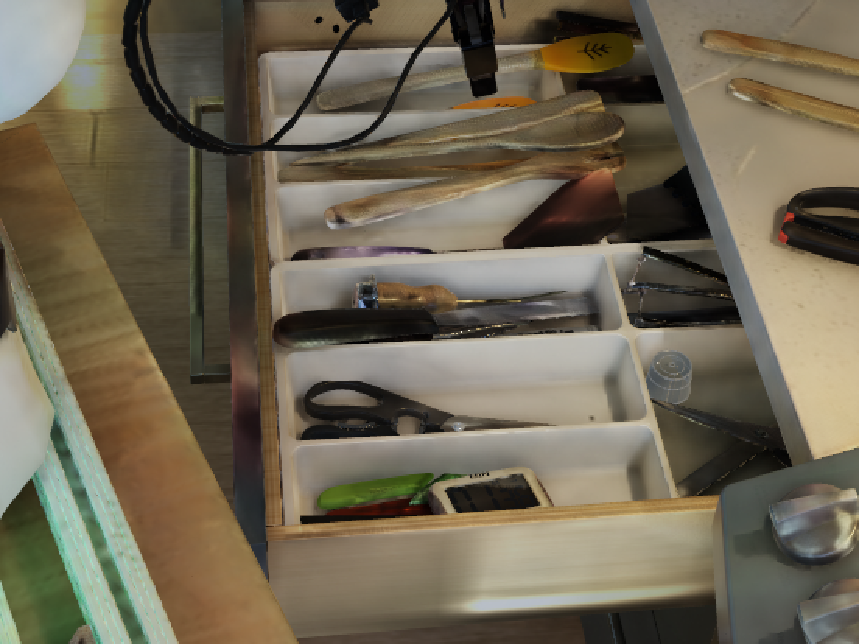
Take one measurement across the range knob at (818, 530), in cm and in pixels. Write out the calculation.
Physical size ≈ 5.2 cm
Edges: (811, 483), (824, 564)
Apparent size = √((824 − 811)² + (564 − 483)²) = 82 px
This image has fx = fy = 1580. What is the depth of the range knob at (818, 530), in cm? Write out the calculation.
Distance from the camera = focal length × physical size ÷ apparent size = 1580 × 5.2 ÷ 82 = 100.2 cm
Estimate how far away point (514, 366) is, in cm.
124.8
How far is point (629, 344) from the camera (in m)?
1.236
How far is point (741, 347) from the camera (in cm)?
126.8
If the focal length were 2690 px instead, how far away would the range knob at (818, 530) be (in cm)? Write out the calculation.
Distance from the camera = focal length × physical size ÷ apparent size = 2690 × 5.2 ÷ 82 = 170.6 cm
